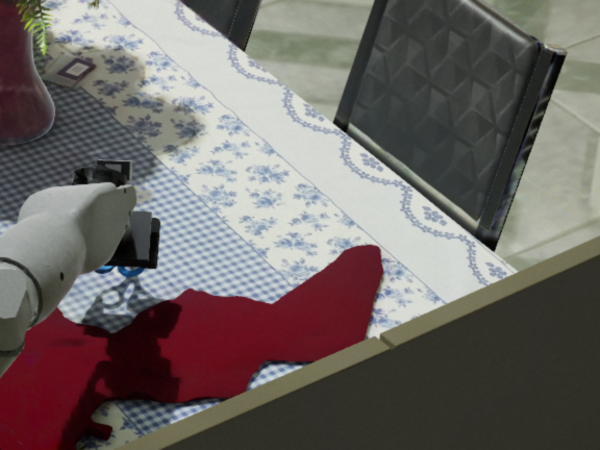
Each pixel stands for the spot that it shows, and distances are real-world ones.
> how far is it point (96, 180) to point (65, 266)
0.24 metres.
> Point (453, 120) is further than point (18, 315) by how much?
1.02 metres.
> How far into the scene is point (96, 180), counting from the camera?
3.68 metres.
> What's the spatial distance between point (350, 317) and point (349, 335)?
0.04 metres.
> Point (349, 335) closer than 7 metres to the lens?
Yes.
